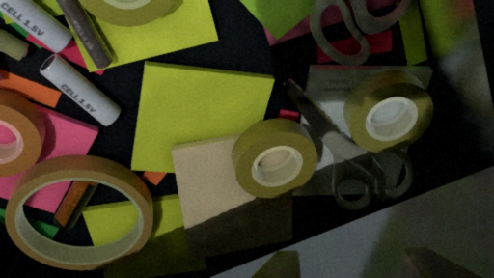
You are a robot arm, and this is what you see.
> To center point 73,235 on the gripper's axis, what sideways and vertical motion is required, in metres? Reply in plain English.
The alignment correction needed for point 73,235 in the tool frame is 0.157 metres to the left and 0.131 metres down.
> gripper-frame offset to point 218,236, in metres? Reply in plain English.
The fingertips will meet point 218,236 after a gripper-frame move of 0.054 metres to the left, 0.130 metres down and 0.275 metres forward.
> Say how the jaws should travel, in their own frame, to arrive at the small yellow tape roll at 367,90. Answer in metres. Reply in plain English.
The gripper should go 0.039 metres to the right, 0.019 metres down and 0.248 metres forward.
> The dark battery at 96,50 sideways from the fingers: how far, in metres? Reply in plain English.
From here, 0.111 metres to the left.
